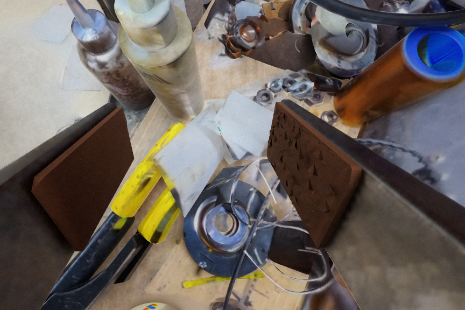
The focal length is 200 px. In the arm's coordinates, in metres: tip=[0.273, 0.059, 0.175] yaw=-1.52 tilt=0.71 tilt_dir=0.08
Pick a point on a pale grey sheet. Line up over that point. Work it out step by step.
Pale grey sheet: at (240, 133)
Going straight down, the gripper lands at: (204, 162)
Error right in the image ≈ 0.035 m
Error up in the image ≈ 0.030 m
Image right, in the arm's axes = (cos(yaw), sin(yaw)) = (cos(-1.52), sin(-1.52)) = (0.051, -0.999)
Image up, in the arm's axes = (-sin(yaw), cos(yaw)) = (0.999, 0.051)
Move = error right × image right + error up × image up = 0.035 × (0.051, -0.999) + 0.030 × (0.999, 0.051) = (0.032, -0.033) m
New position = tip + move = (0.273, 0.059) + (0.032, -0.033) = (0.305, 0.026) m
Length of the move = √(0.032² + (-0.033)²) = 0.046 m
Lined up before the move (within 0.02 m)? 0.046 ≥ 0.02, so no
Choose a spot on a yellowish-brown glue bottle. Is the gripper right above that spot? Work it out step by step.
Yellowish-brown glue bottle: at (168, 80)
Going straight down, the gripper lands at: (204, 162)
Error right in the image ≈ -0.023 m
Error up in the image ≈ 0.047 m
Image right, in the arm's axes = (cos(yaw), sin(yaw)) = (cos(-1.52), sin(-1.52)) = (0.051, -0.999)
Image up, in the arm's axes = (-sin(yaw), cos(yaw)) = (0.999, 0.051)
Move = error right × image right + error up × image up = -0.023 × (0.051, -0.999) + 0.047 × (0.999, 0.051) = (0.046, 0.025) m
New position = tip + move = (0.273, 0.059) + (0.046, 0.025) = (0.319, 0.084) m
Length of the move = √(0.046² + 0.025²) = 0.052 m
Lined up (within 0.02 m)? 0.052 ≥ 0.02, so no
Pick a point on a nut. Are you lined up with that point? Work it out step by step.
Nut: at (317, 96)
Going straight down, the gripper lands at: (204, 162)
Error right in the image ≈ 0.122 m
Error up in the image ≈ 0.073 m
Image right, in the arm's axes = (cos(yaw), sin(yaw)) = (cos(-1.52), sin(-1.52)) = (0.051, -0.999)
Image up, in the arm's axes = (-sin(yaw), cos(yaw)) = (0.999, 0.051)
Move = error right × image right + error up × image up = 0.122 × (0.051, -0.999) + 0.073 × (0.999, 0.051) = (0.079, -0.118) m
New position = tip + move = (0.273, 0.059) + (0.079, -0.118) = (0.352, -0.059) m
Length of the move = √(0.079² + (-0.118)²) = 0.142 m
Lined up (within 0.02 m)? 0.142 ≥ 0.02, so no
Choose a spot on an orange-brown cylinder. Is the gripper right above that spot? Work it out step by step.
Orange-brown cylinder: at (368, 89)
Going straight down, the gripper lands at: (204, 162)
Error right in the image ≈ 0.139 m
Error up in the image ≈ 0.057 m
Image right, in the arm's axes = (cos(yaw), sin(yaw)) = (cos(-1.52), sin(-1.52)) = (0.051, -0.999)
Image up, in the arm's axes = (-sin(yaw), cos(yaw)) = (0.999, 0.051)
Move = error right × image right + error up × image up = 0.139 × (0.051, -0.999) + 0.057 × (0.999, 0.051) = (0.064, -0.136) m
New position = tip + move = (0.273, 0.059) + (0.064, -0.136) = (0.337, -0.077) m
Length of the move = √(0.064² + (-0.136)²) = 0.150 m
Lined up (within 0.02 m)? 0.150 ≥ 0.02, so no
